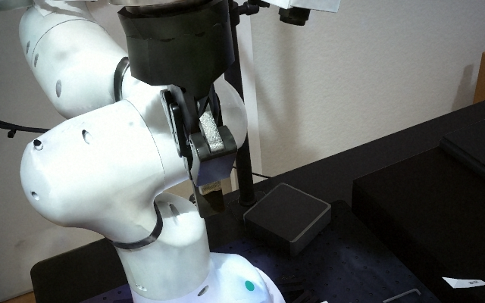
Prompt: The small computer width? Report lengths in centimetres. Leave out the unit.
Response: 12.4

